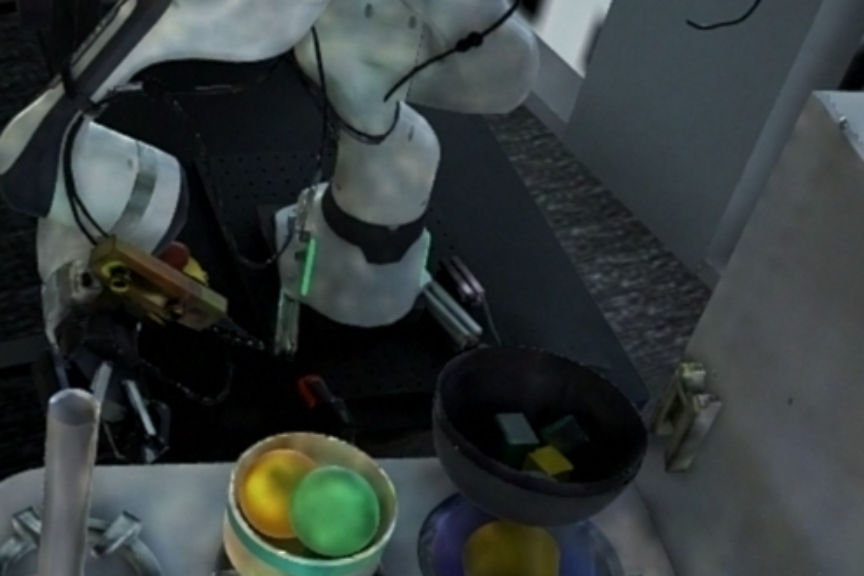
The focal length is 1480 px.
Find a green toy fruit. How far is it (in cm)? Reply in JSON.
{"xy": [332, 522], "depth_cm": 102.0}
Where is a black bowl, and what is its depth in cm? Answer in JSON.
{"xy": [521, 501], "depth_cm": 112.2}
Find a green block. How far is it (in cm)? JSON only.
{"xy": [576, 445], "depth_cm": 119.8}
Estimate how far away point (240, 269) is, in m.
1.821
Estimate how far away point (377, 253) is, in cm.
167.8
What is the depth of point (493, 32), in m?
1.468
